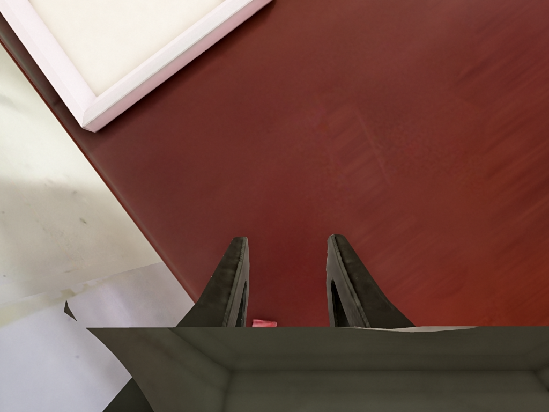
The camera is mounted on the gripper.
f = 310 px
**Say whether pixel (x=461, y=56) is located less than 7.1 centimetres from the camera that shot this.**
no

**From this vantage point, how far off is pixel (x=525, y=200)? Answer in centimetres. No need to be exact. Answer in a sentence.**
From the lens, pixel (x=525, y=200) is about 18 centimetres away.

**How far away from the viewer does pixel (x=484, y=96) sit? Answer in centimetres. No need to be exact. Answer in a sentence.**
From the lens, pixel (x=484, y=96) is about 18 centimetres away.

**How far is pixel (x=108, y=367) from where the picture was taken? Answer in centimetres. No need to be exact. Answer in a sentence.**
The depth of pixel (x=108, y=367) is 42 centimetres.

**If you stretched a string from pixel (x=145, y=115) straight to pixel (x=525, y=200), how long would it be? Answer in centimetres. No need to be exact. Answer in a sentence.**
A string stretched from pixel (x=145, y=115) to pixel (x=525, y=200) would measure 23 centimetres.

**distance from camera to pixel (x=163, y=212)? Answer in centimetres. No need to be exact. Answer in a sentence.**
Looking through the camera, pixel (x=163, y=212) is about 19 centimetres away.

